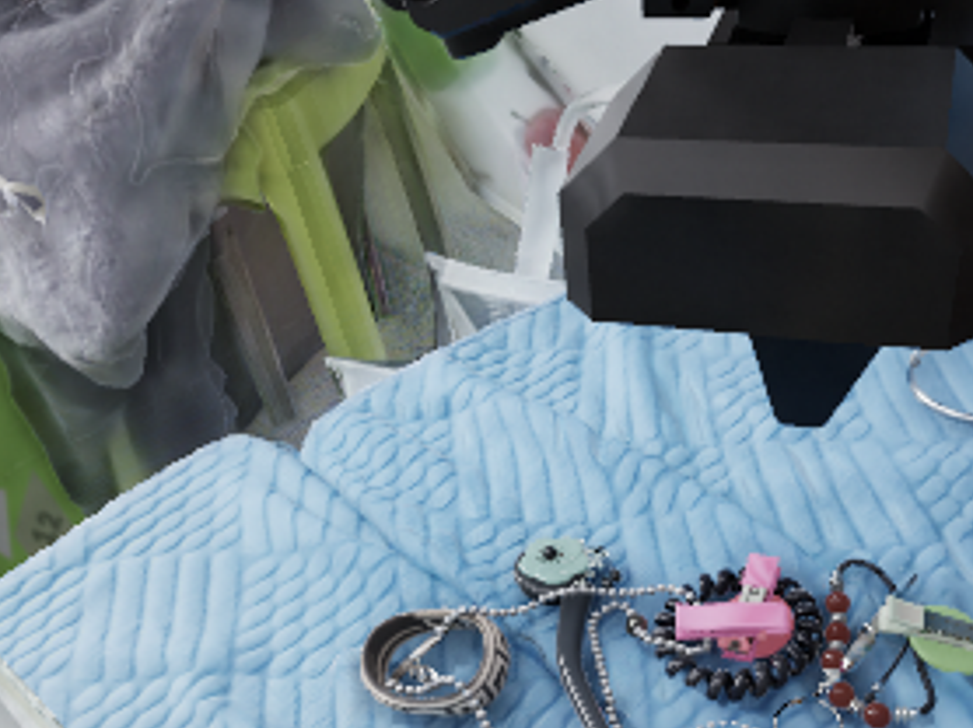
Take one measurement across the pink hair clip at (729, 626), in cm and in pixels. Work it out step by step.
True size ~ 3.6 cm
Edge pixels: (675, 626), (791, 626)
Apparent size = 791 - 675 = 116 px
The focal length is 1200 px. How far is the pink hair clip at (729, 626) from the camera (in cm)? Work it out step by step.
Distance = focal length * true size / apparent size = 1200 * 3.6 / 116 = 37.2 cm
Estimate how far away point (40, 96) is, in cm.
74.5
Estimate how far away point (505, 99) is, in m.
0.943
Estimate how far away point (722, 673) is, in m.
0.369
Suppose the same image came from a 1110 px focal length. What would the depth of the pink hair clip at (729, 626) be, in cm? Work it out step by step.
Distance = focal length * true size / apparent size = 1110 * 3.6 / 116 = 34.4 cm
